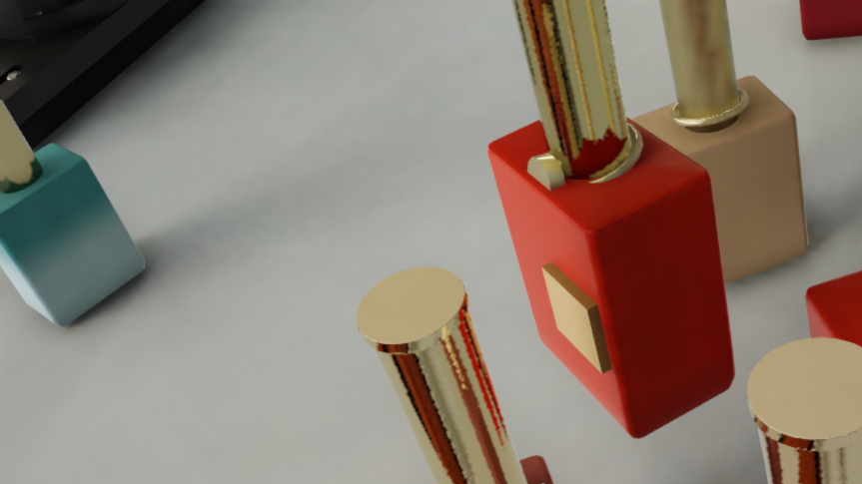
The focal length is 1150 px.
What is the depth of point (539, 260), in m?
0.19
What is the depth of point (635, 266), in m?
0.17
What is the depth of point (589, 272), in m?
0.17
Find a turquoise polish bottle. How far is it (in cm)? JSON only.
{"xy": [68, 228], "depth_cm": 31.2}
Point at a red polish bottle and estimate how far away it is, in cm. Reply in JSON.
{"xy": [631, 301], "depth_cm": 17.7}
